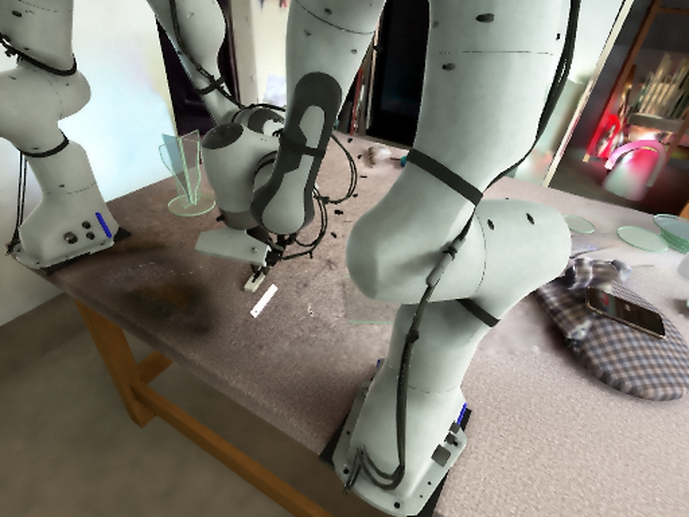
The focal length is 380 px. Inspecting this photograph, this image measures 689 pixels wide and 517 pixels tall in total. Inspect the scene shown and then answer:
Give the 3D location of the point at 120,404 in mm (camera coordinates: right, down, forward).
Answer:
(-860, 560, 1471)

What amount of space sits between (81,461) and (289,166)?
1.385m

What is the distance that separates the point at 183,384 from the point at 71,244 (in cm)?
85.5

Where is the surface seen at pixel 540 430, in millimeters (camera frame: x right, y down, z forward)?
(321, 282, 629)

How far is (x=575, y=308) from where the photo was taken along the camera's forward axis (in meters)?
0.807

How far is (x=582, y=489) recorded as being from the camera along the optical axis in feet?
1.831

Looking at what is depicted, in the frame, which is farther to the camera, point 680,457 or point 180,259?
point 180,259

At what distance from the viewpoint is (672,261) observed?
106.0 cm

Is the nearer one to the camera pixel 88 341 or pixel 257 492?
pixel 257 492

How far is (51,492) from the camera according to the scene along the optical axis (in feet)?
3.996

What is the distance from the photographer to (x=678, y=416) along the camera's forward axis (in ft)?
2.186

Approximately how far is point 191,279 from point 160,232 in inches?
9.06

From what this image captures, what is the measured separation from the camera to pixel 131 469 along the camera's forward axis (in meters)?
1.288

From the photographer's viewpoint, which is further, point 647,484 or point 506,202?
point 647,484

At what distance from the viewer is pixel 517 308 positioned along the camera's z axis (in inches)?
33.97

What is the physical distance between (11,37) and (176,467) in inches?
49.81

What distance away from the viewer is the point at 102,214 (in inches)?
36.64
